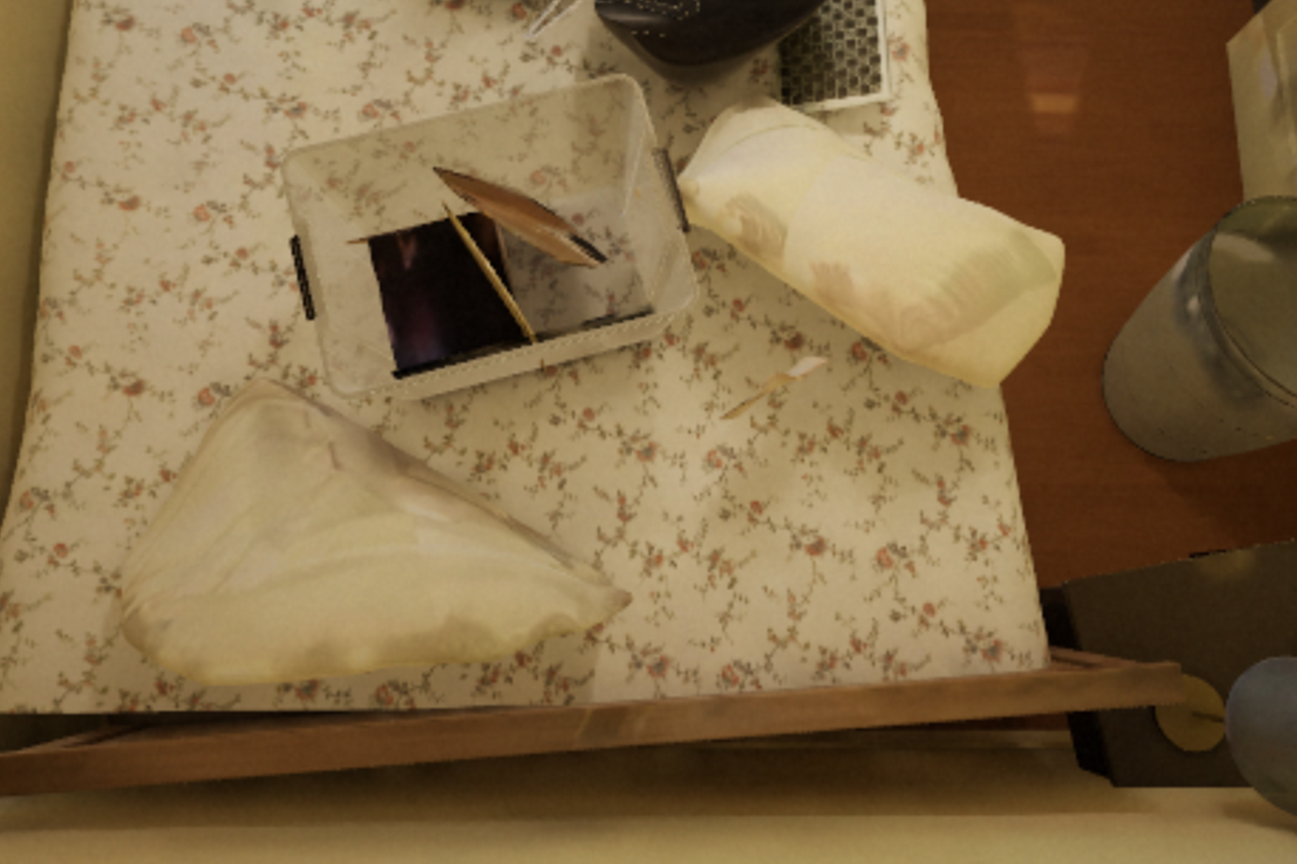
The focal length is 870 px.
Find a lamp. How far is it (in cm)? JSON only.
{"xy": [1295, 752], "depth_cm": 117.2}
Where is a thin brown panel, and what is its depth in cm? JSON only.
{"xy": [550, 239], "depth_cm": 131.0}
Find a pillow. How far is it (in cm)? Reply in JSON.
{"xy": [310, 502], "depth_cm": 127.4}
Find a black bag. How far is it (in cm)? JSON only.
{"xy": [698, 7], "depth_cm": 143.2}
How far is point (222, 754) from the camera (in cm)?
119.4
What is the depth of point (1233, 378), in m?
1.816
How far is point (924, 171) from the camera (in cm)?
157.4
